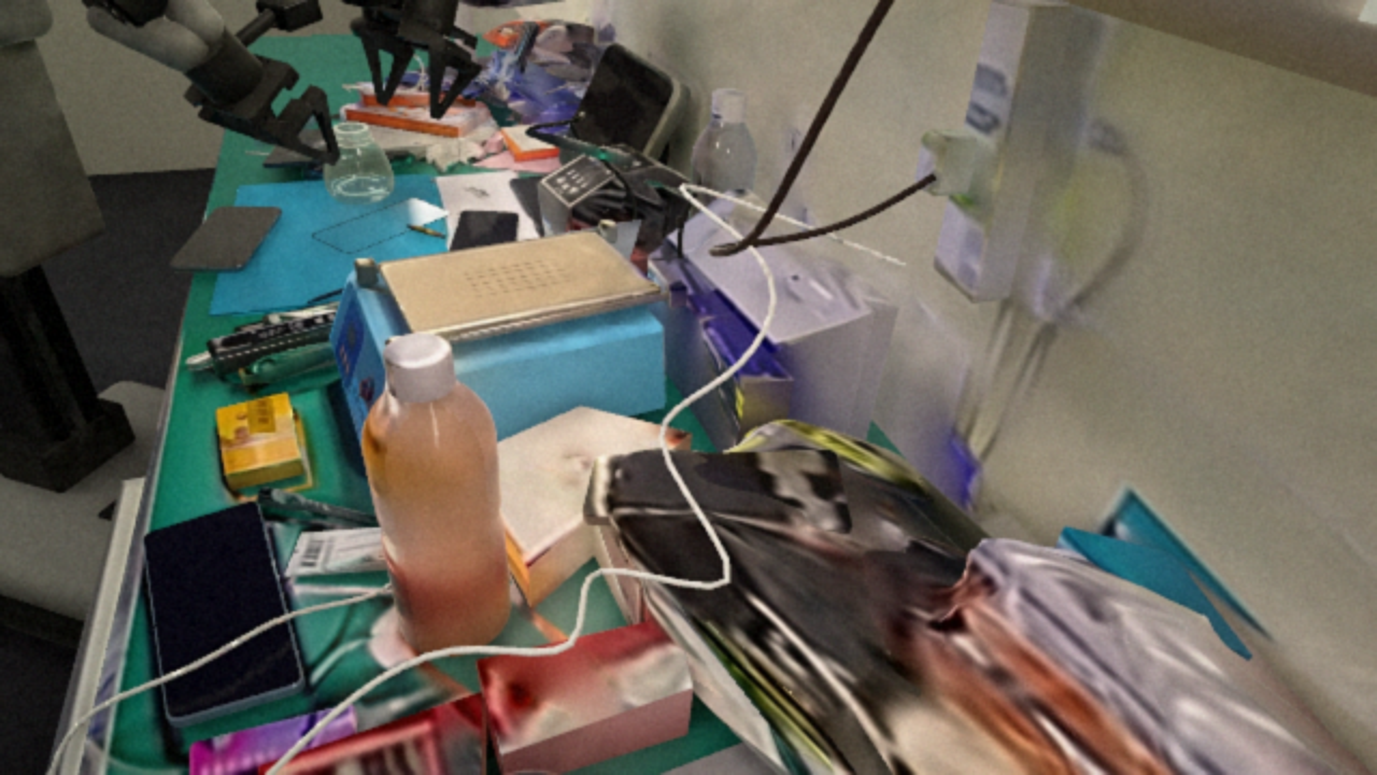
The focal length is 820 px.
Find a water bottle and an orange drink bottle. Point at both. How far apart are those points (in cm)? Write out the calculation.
Water bottle: pixel (719, 162), depth ≈ 74.5 cm
Orange drink bottle: pixel (416, 461), depth ≈ 40.2 cm
Offset in the image plane ≈ 28.9 cm
Depth offset = 74.5 - 40.2 = 34.3 cm
Total distance = sqrt(offset in the image plane^2 + depth offset^2) = sqrt(28.9^2 + 34.3^2) = 44.9 cm
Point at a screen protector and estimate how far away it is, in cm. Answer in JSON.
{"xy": [414, 209], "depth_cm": 99.2}
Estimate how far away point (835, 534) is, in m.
0.48
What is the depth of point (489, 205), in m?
1.02
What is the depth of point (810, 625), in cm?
43.1
